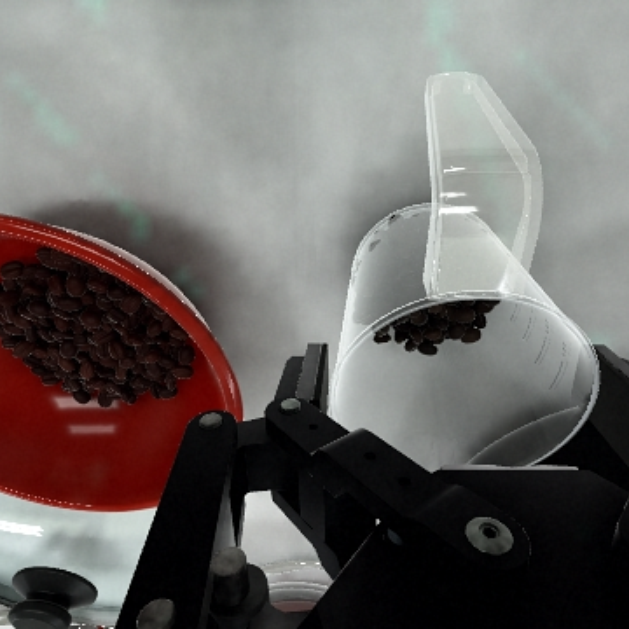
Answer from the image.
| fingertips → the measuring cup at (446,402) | 3 cm. |
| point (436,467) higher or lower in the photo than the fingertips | Lower. |
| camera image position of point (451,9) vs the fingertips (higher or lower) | Higher. |
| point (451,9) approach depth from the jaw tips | 3 cm. |
